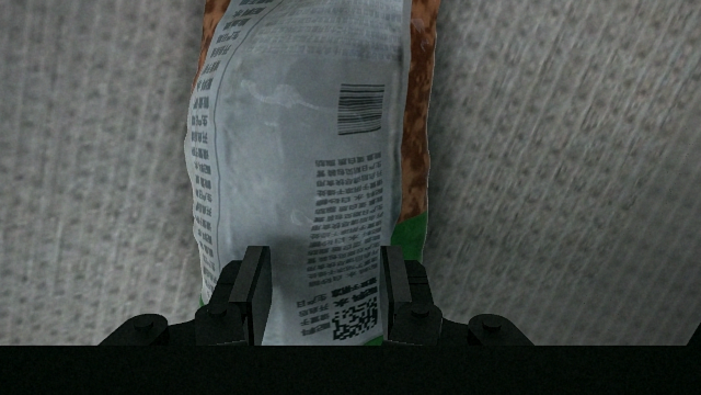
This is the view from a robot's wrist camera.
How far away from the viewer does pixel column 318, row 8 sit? It's about 207 millimeters away.
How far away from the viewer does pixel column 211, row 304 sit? It's about 176 millimeters away.
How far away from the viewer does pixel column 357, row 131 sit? It's about 213 millimeters away.
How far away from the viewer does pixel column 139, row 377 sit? It's about 47 millimeters away.
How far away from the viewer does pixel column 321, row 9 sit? It's about 207 millimeters away.
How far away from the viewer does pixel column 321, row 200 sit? It's about 222 millimeters away.
